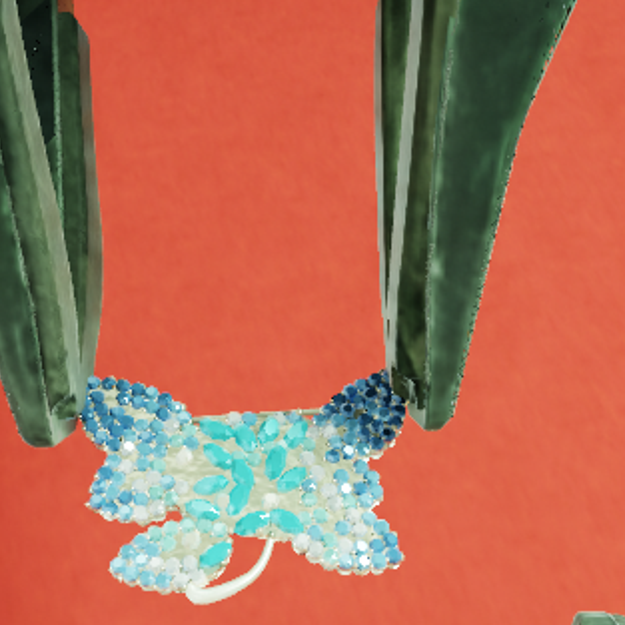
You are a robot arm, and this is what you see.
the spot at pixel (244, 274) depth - 11.7 inches
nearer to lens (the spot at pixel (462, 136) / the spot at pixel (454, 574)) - The spot at pixel (462, 136)
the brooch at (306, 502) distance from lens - 4.4 inches
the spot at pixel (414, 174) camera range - 3.9 inches
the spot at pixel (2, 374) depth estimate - 4.1 inches
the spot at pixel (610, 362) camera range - 11.2 inches
